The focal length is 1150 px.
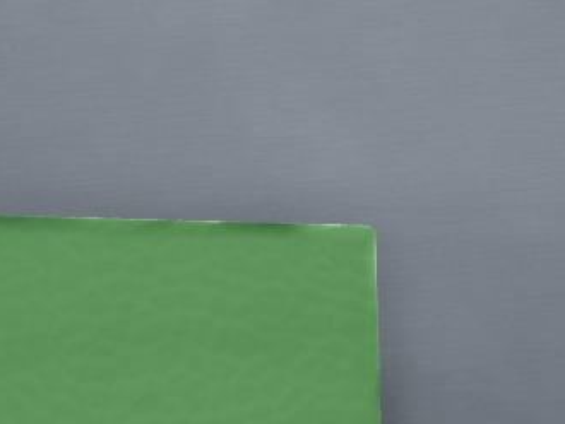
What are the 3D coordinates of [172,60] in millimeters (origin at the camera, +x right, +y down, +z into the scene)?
(-24, -33, 255)

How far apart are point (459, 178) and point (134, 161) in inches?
2.73

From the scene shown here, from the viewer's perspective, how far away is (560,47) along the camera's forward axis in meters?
0.263

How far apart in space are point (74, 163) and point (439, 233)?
7.8 centimetres

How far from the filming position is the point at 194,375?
0.166m

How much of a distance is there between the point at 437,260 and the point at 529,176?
0.095 feet

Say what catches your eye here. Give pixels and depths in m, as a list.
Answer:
- green cube (132, 387): 0.164 m

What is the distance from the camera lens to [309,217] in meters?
0.242

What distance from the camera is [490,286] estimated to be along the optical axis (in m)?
0.239

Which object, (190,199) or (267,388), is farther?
(190,199)

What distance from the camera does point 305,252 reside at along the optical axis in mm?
174

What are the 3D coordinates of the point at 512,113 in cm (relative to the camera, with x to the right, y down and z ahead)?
(5.1, -2.2, 25.5)

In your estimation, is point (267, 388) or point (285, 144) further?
point (285, 144)

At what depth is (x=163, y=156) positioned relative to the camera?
24.6 cm

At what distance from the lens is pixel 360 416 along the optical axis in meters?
0.165

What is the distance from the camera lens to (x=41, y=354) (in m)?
0.165

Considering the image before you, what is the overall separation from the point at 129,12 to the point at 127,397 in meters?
0.119

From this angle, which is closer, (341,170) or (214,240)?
(214,240)
